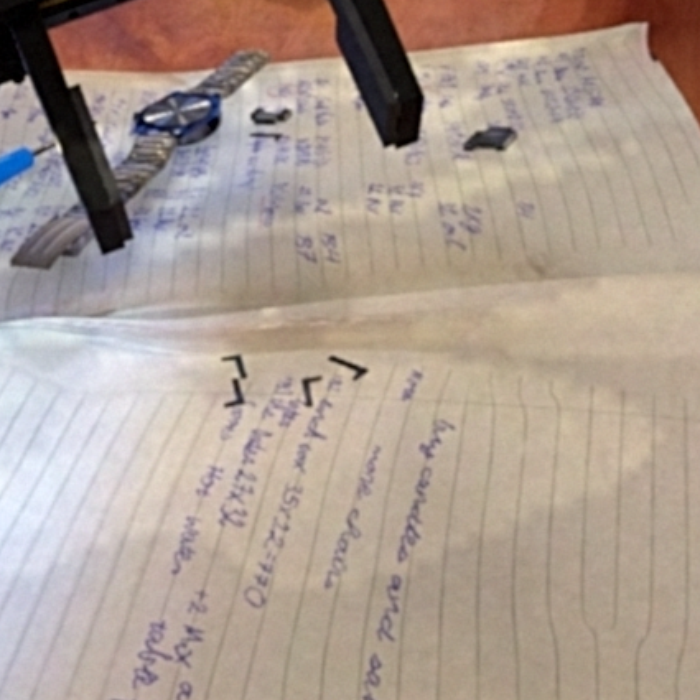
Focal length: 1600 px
The silver watch near (178, 129) from pixel (152, 494), distance?
[A] 28.7 cm [B] 20.0 cm [C] 41.0 cm [D] 58.7 cm
B
Does the gap between the lens and the silver watch near (178, 129) exceed 80 cm?
[A] Yes [B] No
B
what's the real distance pixel (221, 224) to pixel (45, 410)
[A] 2.5 cm [B] 5.0 cm [C] 10.1 cm [D] 20.2 cm
C
Looking at this photo, is pixel (168, 135) farther from the camera than pixel (519, 621)?
[A] No [B] Yes
B
If I'm looking through this camera, how far away is pixel (221, 224)?
[A] 129.7 cm [B] 28.7 cm [C] 78.5 cm [D] 47.5 cm
D
